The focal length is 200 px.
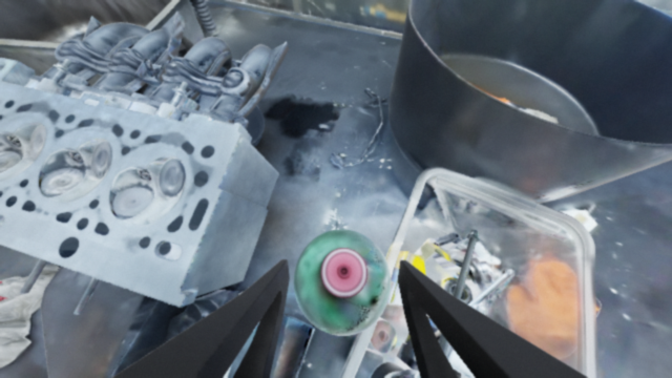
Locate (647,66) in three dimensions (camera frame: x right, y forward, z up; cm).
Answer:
(45.8, 29.6, 18.0)

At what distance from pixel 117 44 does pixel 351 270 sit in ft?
1.57

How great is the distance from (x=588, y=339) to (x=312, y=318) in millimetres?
262

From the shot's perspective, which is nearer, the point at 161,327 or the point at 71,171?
the point at 71,171

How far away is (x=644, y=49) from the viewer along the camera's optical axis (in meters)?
0.30

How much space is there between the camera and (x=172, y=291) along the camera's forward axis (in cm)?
16.2

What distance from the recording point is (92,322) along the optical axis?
24.7cm

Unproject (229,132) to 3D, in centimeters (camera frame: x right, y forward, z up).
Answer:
(-10.5, 19.9, 5.6)

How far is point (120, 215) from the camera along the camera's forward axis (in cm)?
18.5

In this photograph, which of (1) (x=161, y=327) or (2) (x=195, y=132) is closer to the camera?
(2) (x=195, y=132)

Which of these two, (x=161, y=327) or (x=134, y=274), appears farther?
(x=161, y=327)

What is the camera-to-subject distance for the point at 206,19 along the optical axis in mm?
623

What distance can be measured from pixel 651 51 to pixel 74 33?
4.467 feet

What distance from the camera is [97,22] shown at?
1.038 ft

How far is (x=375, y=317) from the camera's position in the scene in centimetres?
13.1

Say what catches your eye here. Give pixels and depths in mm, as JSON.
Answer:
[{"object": "long metal rod", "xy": [458, 289], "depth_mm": 263}]

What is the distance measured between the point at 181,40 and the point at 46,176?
0.25 metres

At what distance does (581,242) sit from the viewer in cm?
22.6
